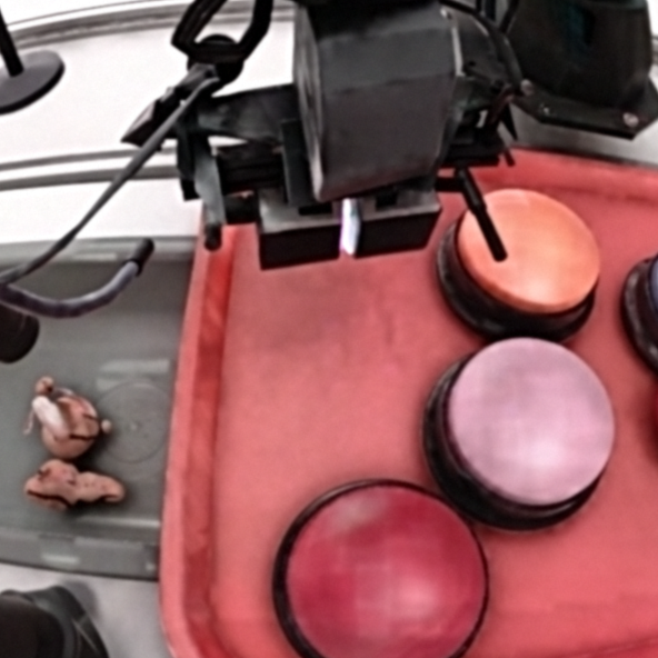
Verify: width of the pink button at (541,408) > 20 centimeters?
No.
